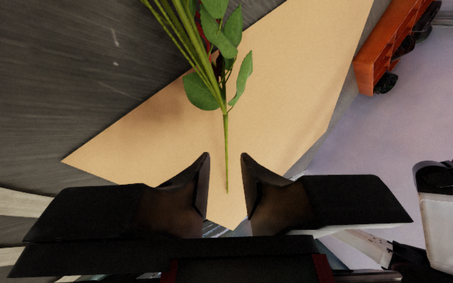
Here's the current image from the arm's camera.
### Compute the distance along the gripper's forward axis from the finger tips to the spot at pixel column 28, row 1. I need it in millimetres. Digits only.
33

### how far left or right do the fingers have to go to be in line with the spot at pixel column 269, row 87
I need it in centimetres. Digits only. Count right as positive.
+7.7

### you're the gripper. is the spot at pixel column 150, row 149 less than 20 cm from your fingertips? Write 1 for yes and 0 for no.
1

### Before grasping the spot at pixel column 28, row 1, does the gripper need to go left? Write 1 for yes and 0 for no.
1

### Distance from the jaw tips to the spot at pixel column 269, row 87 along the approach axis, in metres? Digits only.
0.137

